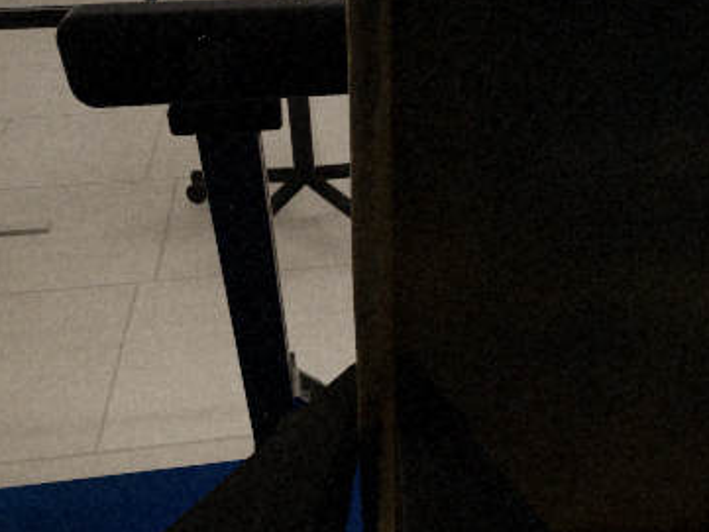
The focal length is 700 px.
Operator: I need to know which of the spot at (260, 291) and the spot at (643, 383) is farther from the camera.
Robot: spot at (260, 291)
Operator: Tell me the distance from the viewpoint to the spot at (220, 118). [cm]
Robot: 22.8
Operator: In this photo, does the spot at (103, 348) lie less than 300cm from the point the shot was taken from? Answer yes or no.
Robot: yes
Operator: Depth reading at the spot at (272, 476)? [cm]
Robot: 10.6
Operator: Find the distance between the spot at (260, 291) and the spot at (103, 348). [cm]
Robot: 131.0
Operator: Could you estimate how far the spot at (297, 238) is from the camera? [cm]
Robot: 178.4
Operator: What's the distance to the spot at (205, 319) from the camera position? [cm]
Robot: 153.9
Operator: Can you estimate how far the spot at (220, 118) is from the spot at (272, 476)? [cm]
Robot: 14.9
